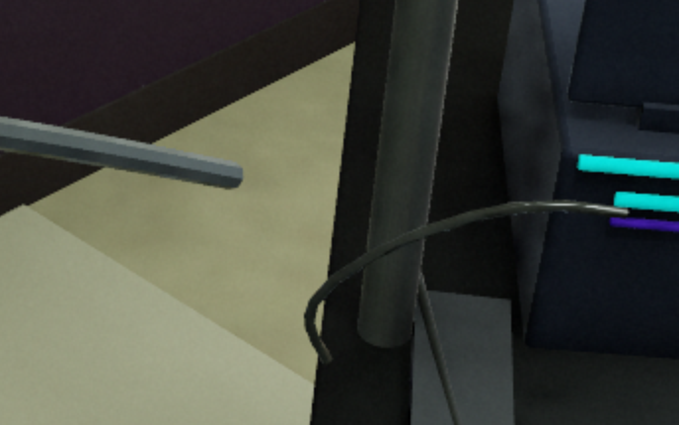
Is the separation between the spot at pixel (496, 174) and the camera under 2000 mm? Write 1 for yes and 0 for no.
1
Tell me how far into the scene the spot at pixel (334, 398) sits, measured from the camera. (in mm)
937 mm.
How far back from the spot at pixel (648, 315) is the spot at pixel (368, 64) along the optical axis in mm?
233 mm.
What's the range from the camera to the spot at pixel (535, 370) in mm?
969 mm.
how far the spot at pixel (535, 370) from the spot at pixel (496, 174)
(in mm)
177 mm.
